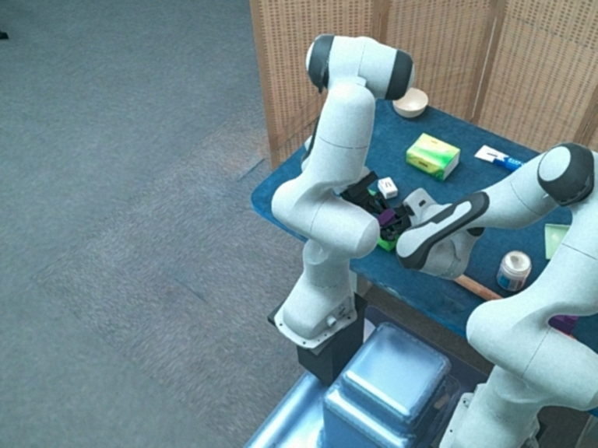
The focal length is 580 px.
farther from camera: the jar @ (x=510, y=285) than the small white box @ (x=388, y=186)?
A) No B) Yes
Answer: A) No
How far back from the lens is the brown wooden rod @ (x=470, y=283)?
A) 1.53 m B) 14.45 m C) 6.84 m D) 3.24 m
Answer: A) 1.53 m
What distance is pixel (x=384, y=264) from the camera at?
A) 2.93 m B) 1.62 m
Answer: B) 1.62 m
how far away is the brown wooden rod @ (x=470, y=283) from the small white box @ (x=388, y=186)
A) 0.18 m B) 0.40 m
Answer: B) 0.40 m
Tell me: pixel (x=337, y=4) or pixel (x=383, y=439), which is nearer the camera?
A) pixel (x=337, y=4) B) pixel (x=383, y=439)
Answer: B) pixel (x=383, y=439)
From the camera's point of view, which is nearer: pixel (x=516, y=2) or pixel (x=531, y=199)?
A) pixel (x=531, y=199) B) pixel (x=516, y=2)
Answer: A) pixel (x=531, y=199)
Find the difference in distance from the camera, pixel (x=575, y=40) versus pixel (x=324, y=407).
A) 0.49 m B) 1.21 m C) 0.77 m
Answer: C) 0.77 m
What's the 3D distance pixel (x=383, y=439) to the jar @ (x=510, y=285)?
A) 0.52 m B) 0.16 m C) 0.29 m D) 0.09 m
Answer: A) 0.52 m
